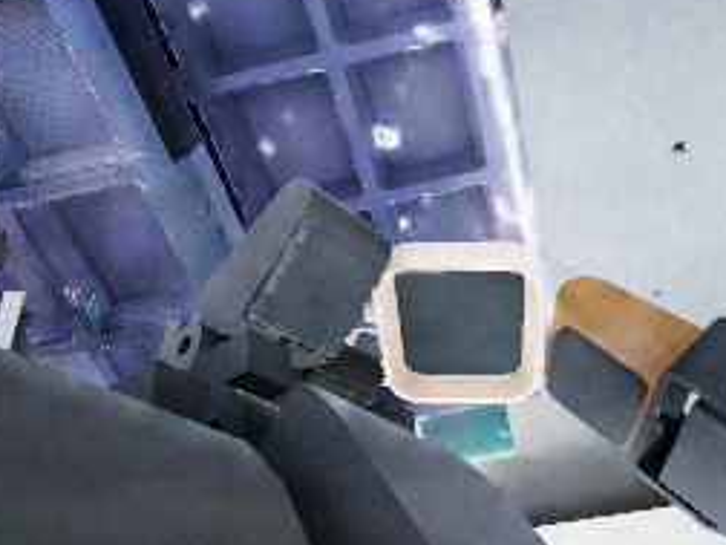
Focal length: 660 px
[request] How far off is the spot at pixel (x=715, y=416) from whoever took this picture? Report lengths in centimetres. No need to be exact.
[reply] 11 centimetres
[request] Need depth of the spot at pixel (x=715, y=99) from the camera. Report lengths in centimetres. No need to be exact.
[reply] 52 centimetres
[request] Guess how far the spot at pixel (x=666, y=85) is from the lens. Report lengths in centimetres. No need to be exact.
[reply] 51 centimetres
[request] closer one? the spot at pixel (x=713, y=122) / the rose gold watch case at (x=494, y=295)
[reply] The rose gold watch case at (x=494, y=295)
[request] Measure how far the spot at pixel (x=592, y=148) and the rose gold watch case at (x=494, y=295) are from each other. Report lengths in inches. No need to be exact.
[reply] 18 inches
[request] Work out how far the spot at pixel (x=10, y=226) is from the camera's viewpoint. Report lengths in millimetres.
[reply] 291 millimetres
